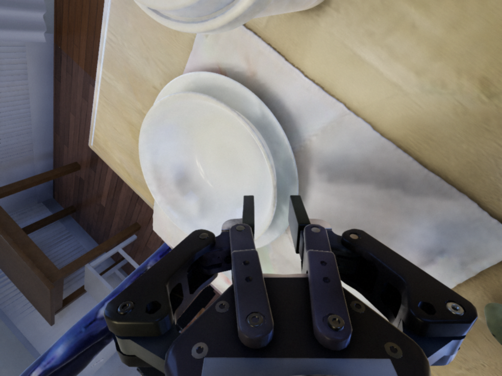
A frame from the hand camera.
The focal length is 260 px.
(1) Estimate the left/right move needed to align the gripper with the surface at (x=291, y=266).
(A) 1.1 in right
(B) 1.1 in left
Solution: (A) 1.1 in right
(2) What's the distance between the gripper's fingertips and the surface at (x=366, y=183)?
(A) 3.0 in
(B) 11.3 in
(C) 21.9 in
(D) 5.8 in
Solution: (A) 3.0 in
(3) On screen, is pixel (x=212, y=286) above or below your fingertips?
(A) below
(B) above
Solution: (A) below
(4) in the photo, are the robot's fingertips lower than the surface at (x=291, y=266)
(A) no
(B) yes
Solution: (A) no
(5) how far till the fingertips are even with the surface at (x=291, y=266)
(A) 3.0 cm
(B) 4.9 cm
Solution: (B) 4.9 cm
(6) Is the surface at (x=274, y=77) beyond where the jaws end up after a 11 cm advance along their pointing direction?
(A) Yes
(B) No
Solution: (B) No
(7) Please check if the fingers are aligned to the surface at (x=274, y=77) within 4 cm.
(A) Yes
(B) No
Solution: (B) No
